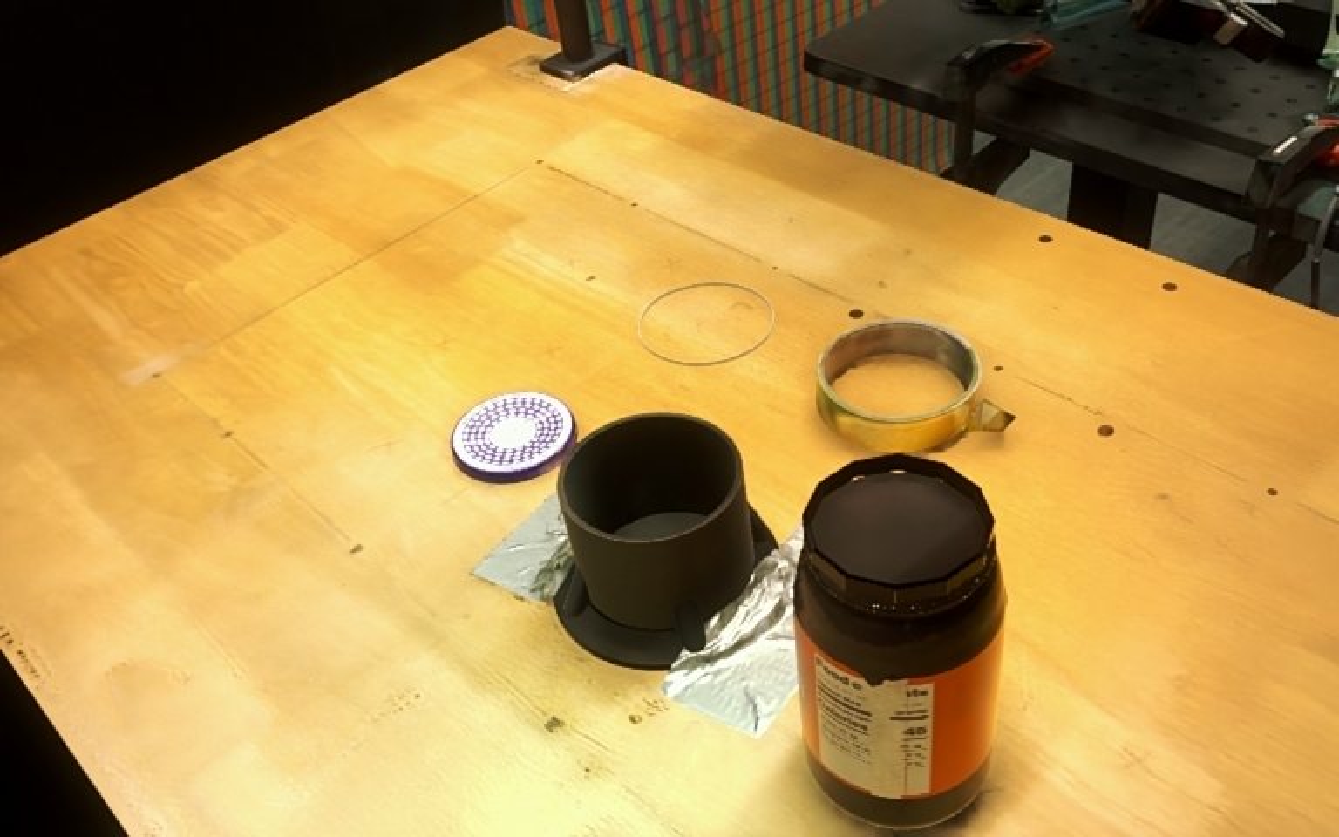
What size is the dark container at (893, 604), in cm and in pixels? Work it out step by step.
Actual span: about 13.8 cm
Edges: (899, 453), (899, 828)
Apparent span = 828 - 453 = 375 px
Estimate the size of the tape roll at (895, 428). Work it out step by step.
Actual span: about 8.4 cm
Edges: (816, 403), (981, 366)
Apparent span = sqrt((981 - 816)^2 + (403 - 366)^2) = 169 px
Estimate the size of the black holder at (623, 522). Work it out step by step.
Actual span: about 11.3 cm
Edges: (663, 671), (670, 411)
Apparent span = sqrt((670 - 663)^2 + (671 - 411)^2) = 260 px
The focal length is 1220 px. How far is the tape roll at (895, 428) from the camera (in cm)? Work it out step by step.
Distance = focal length * actual span / apparent span = 1220 * 8.4 / 169 = 60.6 cm
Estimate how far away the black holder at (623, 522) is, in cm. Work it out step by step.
Distance = focal length * actual span / apparent span = 1220 * 11.3 / 260 = 53.0 cm
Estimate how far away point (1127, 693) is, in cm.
48.1
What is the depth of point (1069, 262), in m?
0.707
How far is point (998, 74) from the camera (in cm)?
92.0
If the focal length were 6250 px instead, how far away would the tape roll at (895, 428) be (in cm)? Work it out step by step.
Distance = focal length * actual span / apparent span = 6250 * 8.4 / 169 = 310.7 cm
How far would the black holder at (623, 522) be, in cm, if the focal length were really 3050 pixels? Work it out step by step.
Distance = focal length * actual span / apparent span = 3050 * 11.3 / 260 = 132.6 cm
